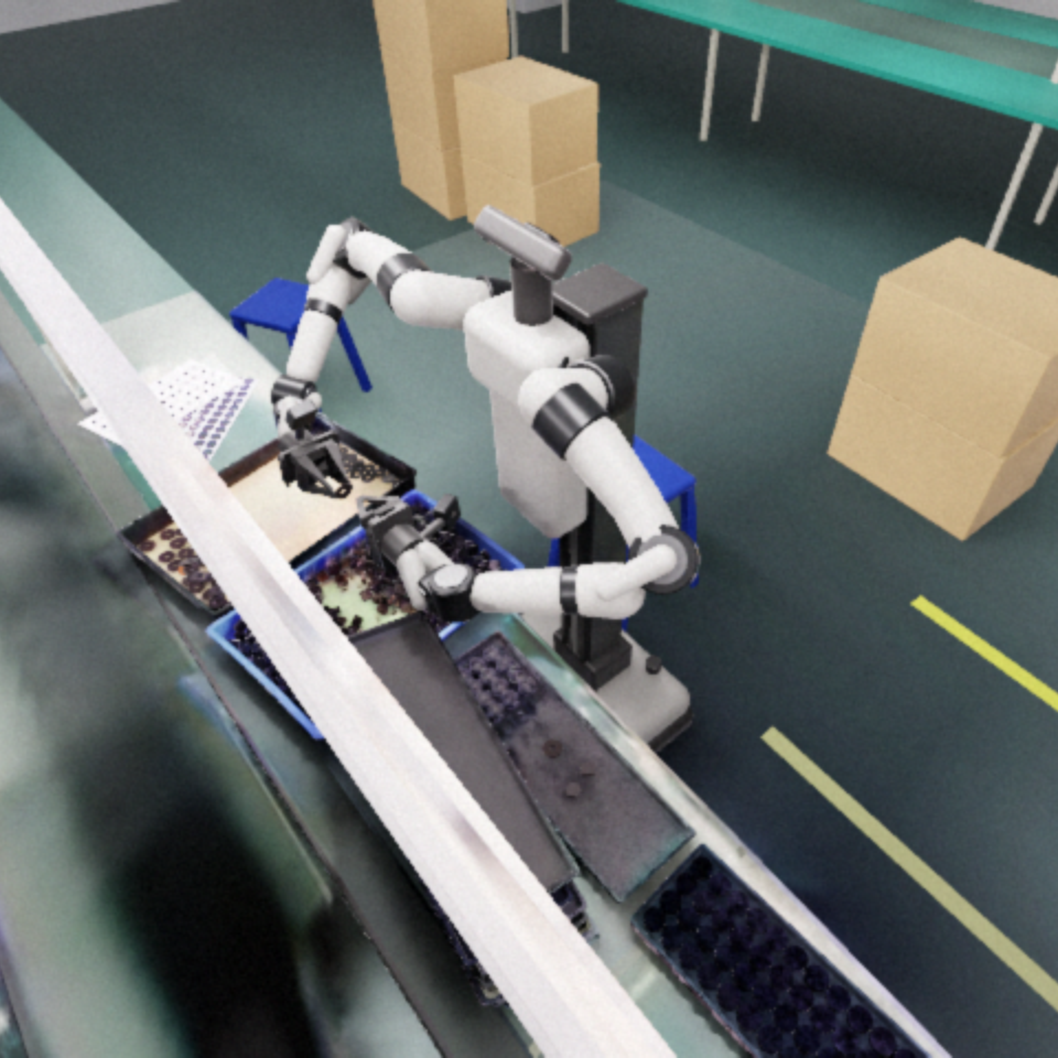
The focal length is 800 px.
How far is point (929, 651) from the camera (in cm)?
223.7
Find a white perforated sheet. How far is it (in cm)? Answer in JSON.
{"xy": [208, 384], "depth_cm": 188.3}
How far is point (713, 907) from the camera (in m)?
1.038
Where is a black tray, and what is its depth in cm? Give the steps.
Pixel: (893, 1028)
Endpoints: (736, 1034), (817, 948)
Size in the image = √((817 - 736)² + (1034 - 948)²) = 118 px
Real size ≈ 14.4 cm
Depth = focal length · real size / size in the image = 800 · 14.4 / 118 = 97.6 cm
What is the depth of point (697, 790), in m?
1.961
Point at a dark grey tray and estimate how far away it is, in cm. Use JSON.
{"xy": [600, 827], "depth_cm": 112.6}
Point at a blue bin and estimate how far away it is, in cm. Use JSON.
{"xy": [349, 594], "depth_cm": 144.0}
